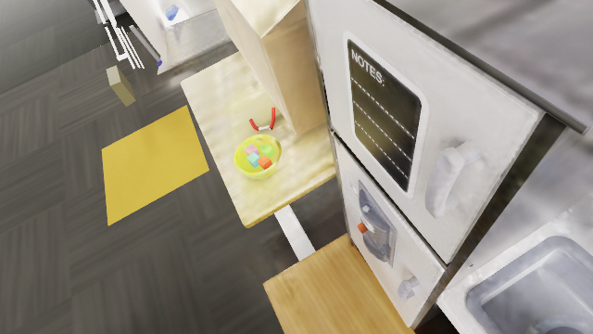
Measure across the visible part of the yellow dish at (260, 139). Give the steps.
Actual span: about 12.8 cm
Opposite edges: (234, 156), (281, 156)
Span in pixels = 281 - 234 = 47 px
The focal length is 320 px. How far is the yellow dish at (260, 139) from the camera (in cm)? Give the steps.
Depth = focal length * actual span / span in pixels = 320 * 12.8 / 47 = 87.1 cm
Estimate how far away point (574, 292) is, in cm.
48.0
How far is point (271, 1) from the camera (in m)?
0.650
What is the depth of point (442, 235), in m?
0.364
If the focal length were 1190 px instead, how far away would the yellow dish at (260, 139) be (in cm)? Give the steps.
Depth = focal length * actual span / span in pixels = 1190 * 12.8 / 47 = 324.1 cm
